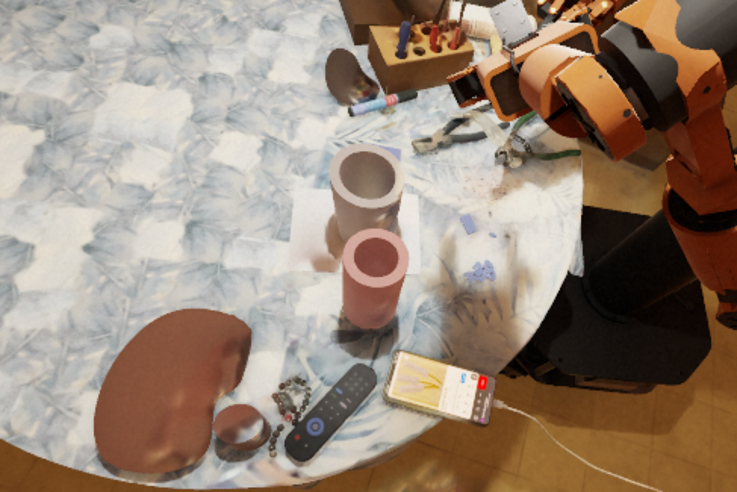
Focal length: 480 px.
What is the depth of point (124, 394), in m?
0.598
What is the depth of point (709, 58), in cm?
19.3
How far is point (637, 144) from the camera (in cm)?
22.0
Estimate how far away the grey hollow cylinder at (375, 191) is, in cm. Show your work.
Physical size ≈ 9.2 cm
Edges: (333, 194), (402, 190)
Size in pixels = √((402 - 333)² + (194 - 190)²) = 69 px
Depth = focal length · physical size / size in pixels = 480 · 9.2 / 69 = 64.0 cm
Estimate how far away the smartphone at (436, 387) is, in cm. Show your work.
Physical size ≈ 18.0 cm
Edges: (387, 373), (506, 407)
Size in pixels = √((506 - 387)² + (407 - 373)²) = 124 px
Depth = focal length · physical size / size in pixels = 480 · 18.0 / 124 = 69.7 cm
